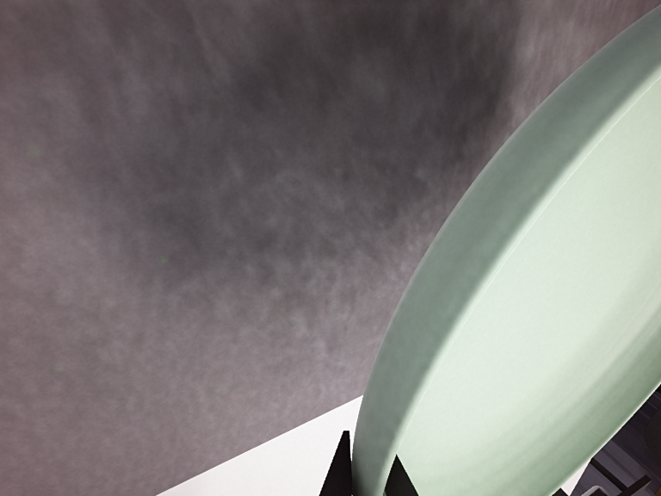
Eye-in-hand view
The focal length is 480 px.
Q1. Give the depth of the point at (150, 382) relative to the camera. Use millimetres. Answer in a sentence.
A1. In camera coordinates, the point at (150, 382) has a depth of 223 millimeters.

Q2. From the camera's point of view, is the point at (379, 180) or the point at (21, 124) farther away? Answer in a sentence.
A2. Checking the point at (21, 124) against the point at (379, 180), the farther from the camera turns out to be the point at (379, 180).

Q3. Tell me: the point at (394, 488) or the point at (422, 437), which is nearer the camera? Answer in a sentence.
A3. Comparing how far the point at (394, 488) and the point at (422, 437) are from the camera, the nearer is the point at (394, 488).

Q4. In this image, is the point at (454, 381) over 100 millimeters away from the camera?
A4. yes

Q5. How long would a straight line from the point at (123, 427) to the point at (454, 381) be in millimetres? Answer in a sentence.
A5. The distance from the point at (123, 427) to the point at (454, 381) is 162 millimeters.

